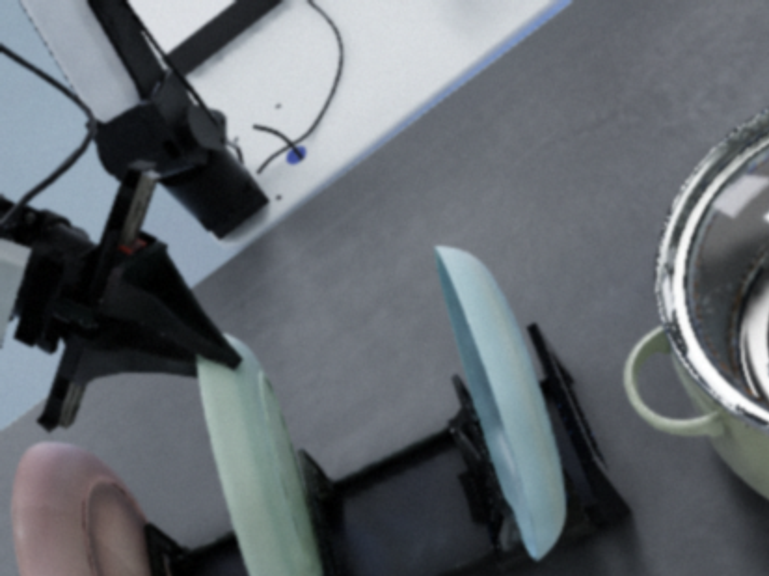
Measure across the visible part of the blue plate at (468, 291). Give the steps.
True size ≈ 17.4 cm
Edge pixels: (463, 252), (552, 544)
Size in pixels = sqrt((552 - 463)^2 + (544 - 252)^2) = 305 px
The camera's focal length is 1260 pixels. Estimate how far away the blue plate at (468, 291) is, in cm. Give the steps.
Distance = focal length * true size / size in pixels = 1260 * 17.4 / 305 = 71.9 cm
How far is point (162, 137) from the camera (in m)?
0.938
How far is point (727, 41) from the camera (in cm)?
97.6
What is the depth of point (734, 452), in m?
0.716
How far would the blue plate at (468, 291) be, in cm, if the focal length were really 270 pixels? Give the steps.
Distance = focal length * true size / size in pixels = 270 * 17.4 / 305 = 15.4 cm
